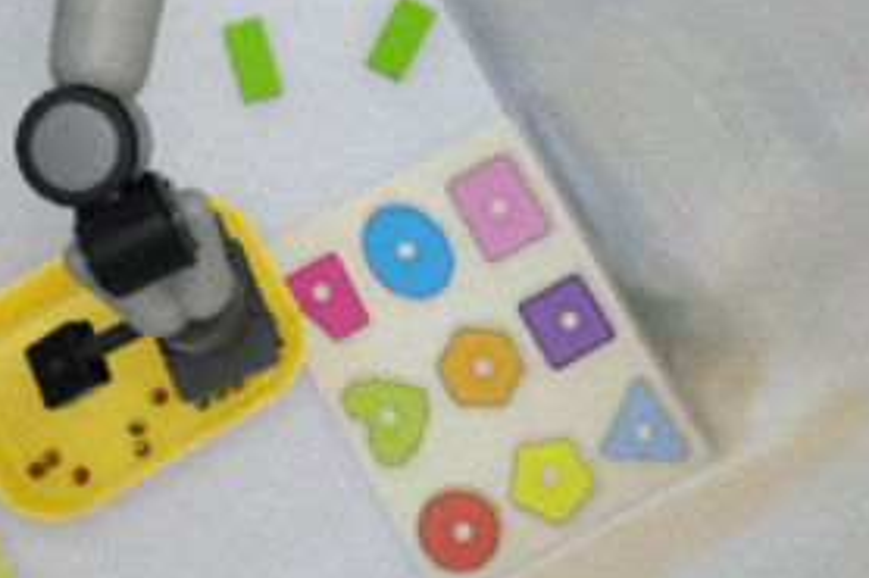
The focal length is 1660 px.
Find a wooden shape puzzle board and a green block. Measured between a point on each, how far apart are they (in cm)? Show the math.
Wooden shape puzzle board: at (470, 438), depth ≈ 115.1 cm
Green block: at (395, 48), depth ≈ 119.9 cm
Gap in the image plane ≈ 27.9 cm
Depth gap = 119.9 - 115.1 = 4.8 cm
Distance = √(gap in the image plane² + depth gap²) = √(27.9² + 4.8²) = 28.3 cm
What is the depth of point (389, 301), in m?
1.169
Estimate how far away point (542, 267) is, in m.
1.178
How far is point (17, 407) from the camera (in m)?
1.150
